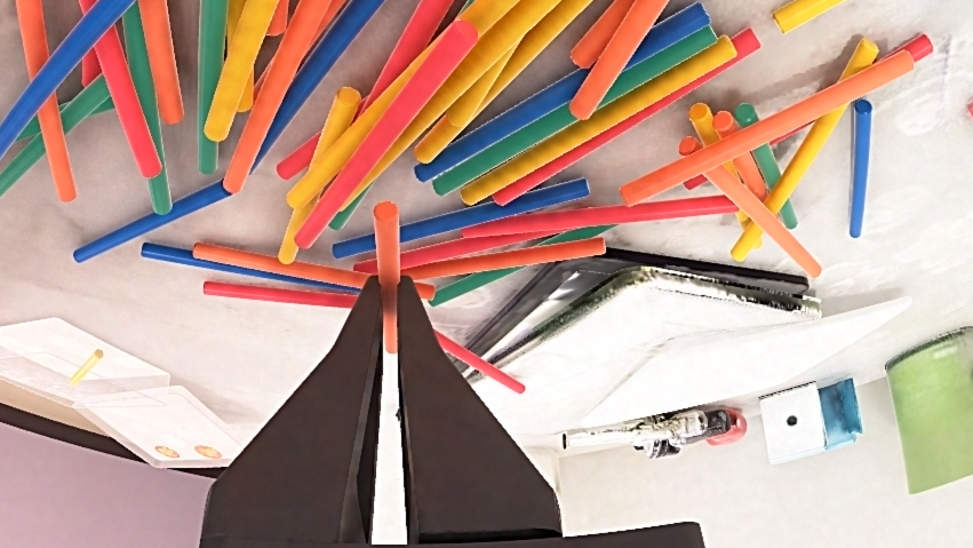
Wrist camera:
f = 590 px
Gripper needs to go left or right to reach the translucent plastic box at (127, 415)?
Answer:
left
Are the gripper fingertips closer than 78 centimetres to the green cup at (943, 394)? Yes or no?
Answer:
Yes.
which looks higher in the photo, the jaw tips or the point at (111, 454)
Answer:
The jaw tips.
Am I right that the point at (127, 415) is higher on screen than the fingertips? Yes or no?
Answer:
No.
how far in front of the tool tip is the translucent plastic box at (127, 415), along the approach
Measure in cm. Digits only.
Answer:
7.0
